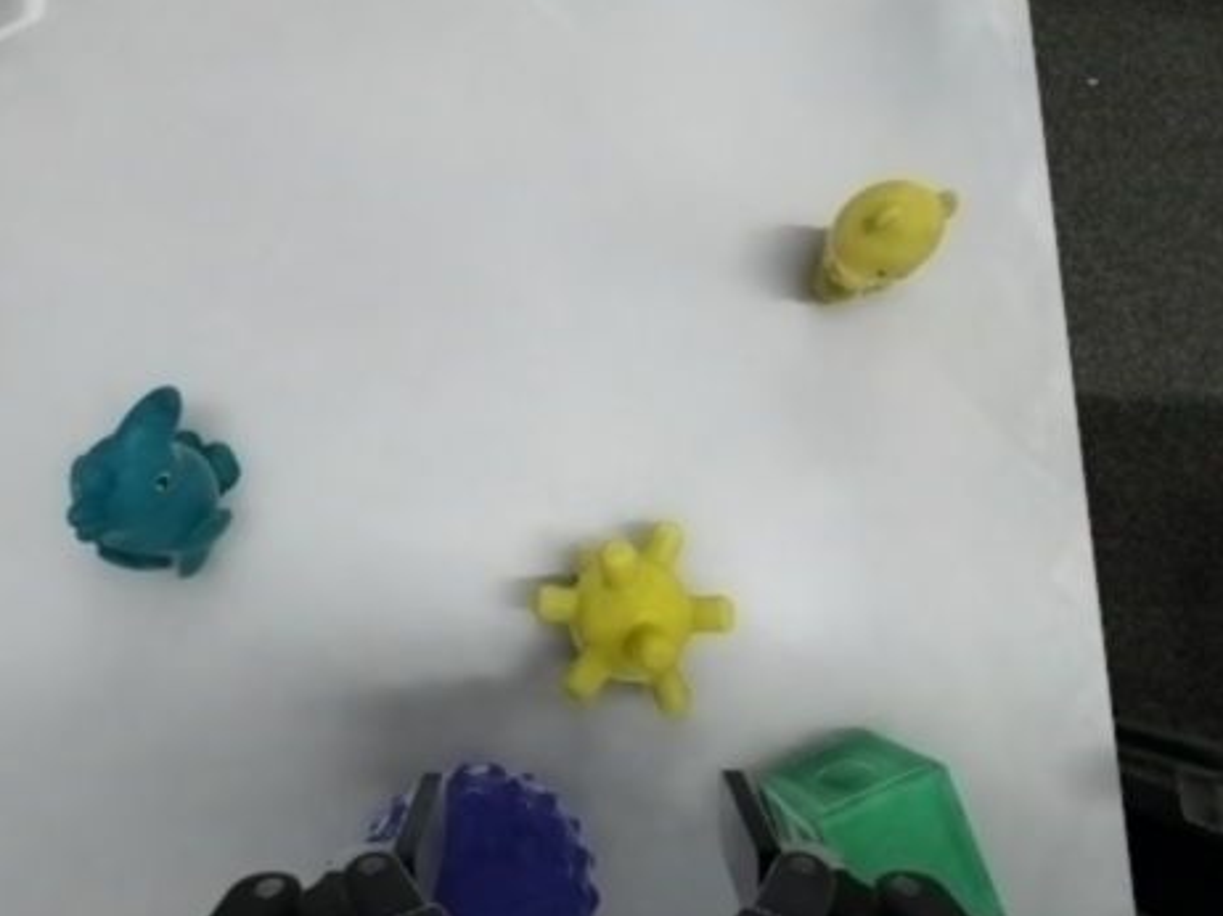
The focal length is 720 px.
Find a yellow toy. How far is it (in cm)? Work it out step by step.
Position in the image: (885, 218)
Endpoints: (834, 218), (921, 265)
Apparent size = sqrt((921 - 834)^2 + (265 - 218)^2) = 99 px
Real size: about 3.9 cm
Depth = focal length * real size / apparent size = 720 * 3.9 / 99 = 28.4 cm
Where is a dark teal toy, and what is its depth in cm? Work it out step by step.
Position in the image: (149, 493)
Endpoints: (98, 553), (214, 442)
Apparent size = sqrt((214 - 98)^2 + (553 - 442)^2) = 161 px
Real size: about 5.9 cm
Depth = focal length * real size / apparent size = 720 * 5.9 / 161 = 26.4 cm
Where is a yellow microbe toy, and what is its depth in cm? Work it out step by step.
Position in the image: (620, 615)
Endpoints: (580, 650), (725, 595)
Apparent size = sqrt((725 - 580)^2 + (650 - 595)^2) = 155 px
Real size: about 5.8 cm
Depth = focal length * real size / apparent size = 720 * 5.8 / 155 = 26.9 cm
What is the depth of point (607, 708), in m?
0.301
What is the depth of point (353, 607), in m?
0.297
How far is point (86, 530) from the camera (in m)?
0.236
